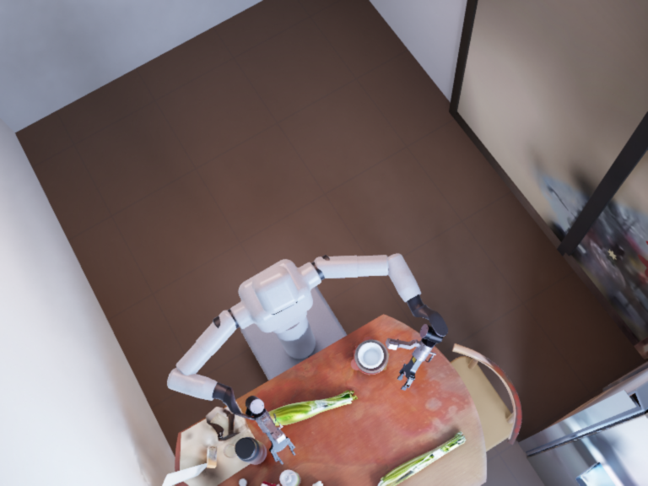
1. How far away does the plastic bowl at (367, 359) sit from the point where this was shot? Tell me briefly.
About 3.17 m from the camera.
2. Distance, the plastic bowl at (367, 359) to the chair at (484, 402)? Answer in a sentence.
I get 0.68 m.
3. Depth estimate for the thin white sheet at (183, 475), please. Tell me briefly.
Depth: 3.06 m.
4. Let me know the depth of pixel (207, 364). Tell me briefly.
About 4.04 m.
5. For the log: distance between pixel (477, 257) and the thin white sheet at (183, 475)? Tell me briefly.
Estimated: 2.07 m.
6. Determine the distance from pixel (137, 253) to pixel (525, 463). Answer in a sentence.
My estimate is 2.53 m.
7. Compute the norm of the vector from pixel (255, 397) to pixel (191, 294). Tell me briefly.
About 1.52 m, straight-line.
